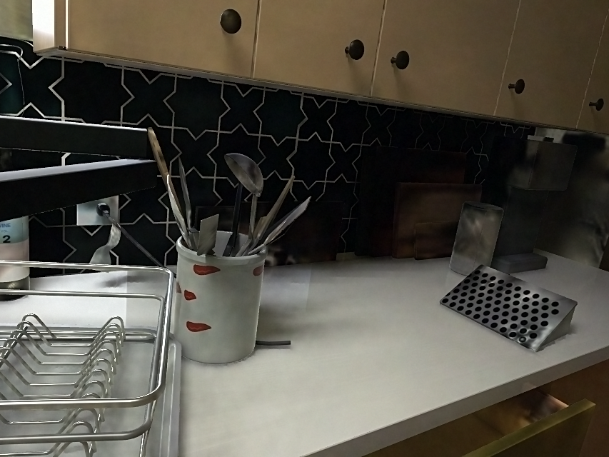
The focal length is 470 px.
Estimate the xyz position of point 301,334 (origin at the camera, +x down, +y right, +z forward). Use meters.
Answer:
(0.191, -0.005, 0.842)

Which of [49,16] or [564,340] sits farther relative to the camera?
[564,340]

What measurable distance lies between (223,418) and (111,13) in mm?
536

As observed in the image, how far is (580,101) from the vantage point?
49.39 inches

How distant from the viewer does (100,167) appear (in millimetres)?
338

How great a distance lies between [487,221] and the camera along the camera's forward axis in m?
1.264

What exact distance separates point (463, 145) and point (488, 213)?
1.208 feet

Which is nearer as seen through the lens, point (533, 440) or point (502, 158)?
point (533, 440)

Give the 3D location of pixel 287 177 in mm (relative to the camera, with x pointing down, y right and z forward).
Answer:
(-131, -44, 1193)

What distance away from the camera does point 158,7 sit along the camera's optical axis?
617mm

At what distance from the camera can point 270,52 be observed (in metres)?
0.725

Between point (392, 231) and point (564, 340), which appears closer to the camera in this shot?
point (564, 340)

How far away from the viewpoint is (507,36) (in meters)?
1.023

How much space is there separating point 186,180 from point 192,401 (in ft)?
1.833

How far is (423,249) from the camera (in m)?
1.401

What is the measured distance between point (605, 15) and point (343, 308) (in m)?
1.002

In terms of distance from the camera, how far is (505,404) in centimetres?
95.7
